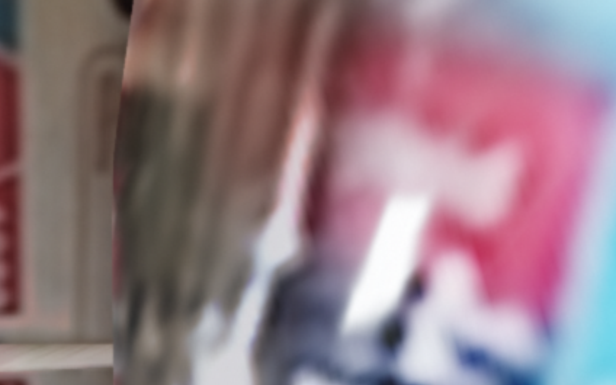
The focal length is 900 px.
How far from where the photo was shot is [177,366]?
2.90 inches

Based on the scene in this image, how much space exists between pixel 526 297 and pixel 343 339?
13 mm

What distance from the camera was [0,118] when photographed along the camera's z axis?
0.118m

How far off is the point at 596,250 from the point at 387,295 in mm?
14

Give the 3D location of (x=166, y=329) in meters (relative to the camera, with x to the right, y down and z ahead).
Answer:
(-0.012, 0.011, 0.075)

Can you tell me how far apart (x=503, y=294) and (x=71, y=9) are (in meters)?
0.080

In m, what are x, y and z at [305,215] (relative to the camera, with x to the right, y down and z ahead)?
(0.000, 0.002, 0.062)

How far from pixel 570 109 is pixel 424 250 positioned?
1.2 cm

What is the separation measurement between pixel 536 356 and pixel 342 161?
1.8 centimetres

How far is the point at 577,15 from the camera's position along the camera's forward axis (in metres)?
0.051

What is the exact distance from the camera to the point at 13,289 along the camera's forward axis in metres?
0.124

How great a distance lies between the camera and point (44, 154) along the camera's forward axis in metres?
0.121

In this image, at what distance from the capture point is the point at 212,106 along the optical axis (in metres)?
0.070

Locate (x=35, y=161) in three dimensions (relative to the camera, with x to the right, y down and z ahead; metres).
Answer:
(-0.035, -0.004, 0.121)

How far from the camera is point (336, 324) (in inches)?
2.35

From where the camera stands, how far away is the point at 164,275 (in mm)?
75

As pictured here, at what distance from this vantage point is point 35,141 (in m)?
0.120
